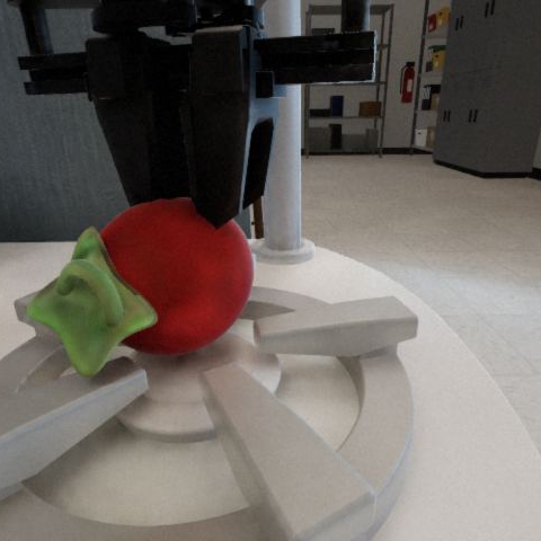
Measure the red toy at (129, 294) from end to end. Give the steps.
True size ≈ 5.6 cm
Opposite edges: (56, 331), (246, 238)
Apparent size = √((246 - 56)² + (331 - 238)²) = 212 px
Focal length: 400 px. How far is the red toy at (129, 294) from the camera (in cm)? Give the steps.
Depth = focal length × true size / apparent size = 400 × 5.6 / 212 = 10.6 cm
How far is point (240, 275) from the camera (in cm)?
11.6
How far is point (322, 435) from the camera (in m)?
0.110
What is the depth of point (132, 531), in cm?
7.8
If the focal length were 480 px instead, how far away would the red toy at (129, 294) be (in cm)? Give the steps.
Depth = focal length × true size / apparent size = 480 × 5.6 / 212 = 12.7 cm
